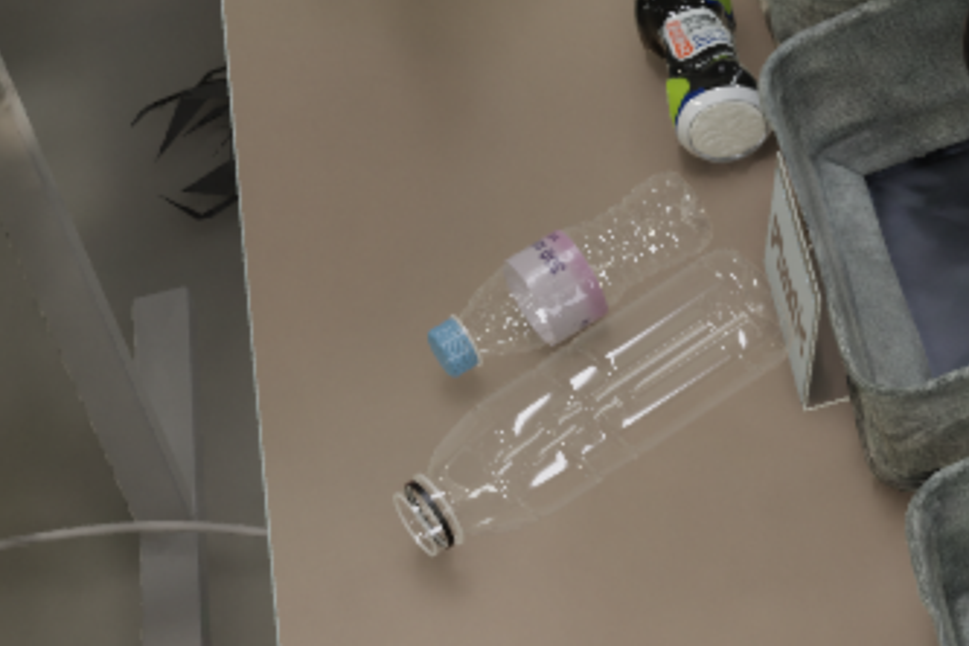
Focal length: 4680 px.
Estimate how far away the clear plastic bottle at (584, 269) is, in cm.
259.0
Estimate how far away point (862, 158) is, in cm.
262.0
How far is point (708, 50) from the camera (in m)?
2.66
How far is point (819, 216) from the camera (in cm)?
255.2
